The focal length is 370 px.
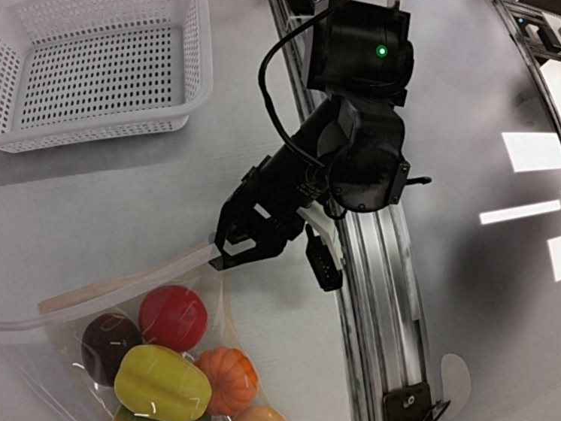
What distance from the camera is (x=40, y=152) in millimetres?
452

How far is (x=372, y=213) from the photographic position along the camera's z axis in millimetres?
498

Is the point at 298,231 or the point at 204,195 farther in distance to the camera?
the point at 204,195

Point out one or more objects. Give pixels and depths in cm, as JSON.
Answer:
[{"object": "white plastic basket", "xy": [191, 11], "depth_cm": 47.1}]

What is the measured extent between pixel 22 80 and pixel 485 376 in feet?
2.828

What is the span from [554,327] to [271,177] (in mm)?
580

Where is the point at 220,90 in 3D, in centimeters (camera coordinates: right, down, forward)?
(-8.5, -17.7, 51.9)

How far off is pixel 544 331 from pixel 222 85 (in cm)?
66.8

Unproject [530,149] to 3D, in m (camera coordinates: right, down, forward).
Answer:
(0.486, -0.123, 0.599)

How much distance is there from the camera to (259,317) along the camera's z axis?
44.1 cm

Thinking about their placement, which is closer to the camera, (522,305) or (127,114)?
(127,114)

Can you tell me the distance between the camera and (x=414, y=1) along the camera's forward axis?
2.147ft

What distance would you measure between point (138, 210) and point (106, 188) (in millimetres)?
57

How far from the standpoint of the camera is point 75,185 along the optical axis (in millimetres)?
448

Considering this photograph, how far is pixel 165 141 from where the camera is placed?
0.484 metres

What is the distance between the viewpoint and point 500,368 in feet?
1.555

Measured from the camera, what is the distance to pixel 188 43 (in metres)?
0.484

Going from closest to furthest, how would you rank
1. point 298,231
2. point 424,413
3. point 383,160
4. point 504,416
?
point 383,160
point 298,231
point 424,413
point 504,416
